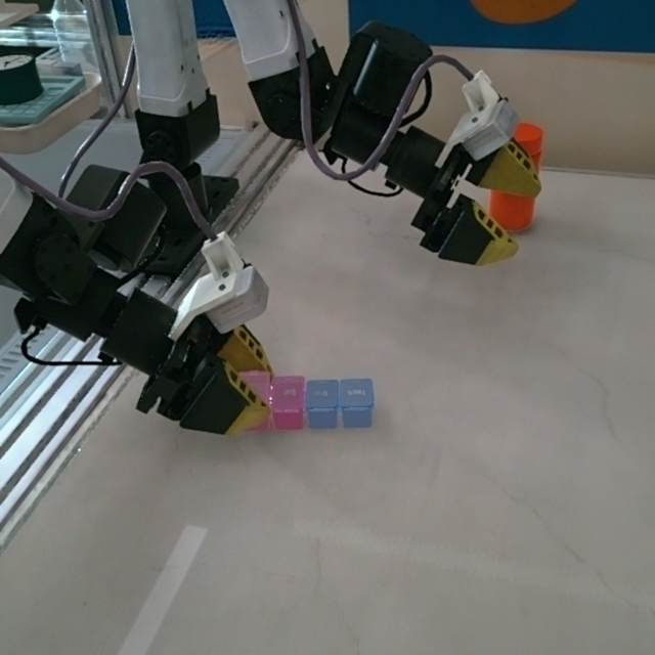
[request] Check if pixel (637, 96) is closer to camera than pixel (267, 563). Answer yes or no.
[reply] No.
[request] What's the camera's distance to pixel (5, 135) (centimetres)? A rough figure will do.
[reply] About 108cm.
[request] What is the distance between pixel (5, 135) and pixel (267, 563), measured point to point (centimetres)? A rough figure will do.
[reply] About 81cm.
[request] How much distance separates the camera from pixel (239, 54) (centimetres)? A rough figure will do.
[reply] About 110cm.
[request] Can you tell how far pixel (227, 86) is from the camera (centimetres)? A rough figure will do.
[reply] About 114cm.
[request] Along the viewing direction, how far away is pixel (437, 128) (centimetres)? A rough figure will do.
[reply] About 108cm.
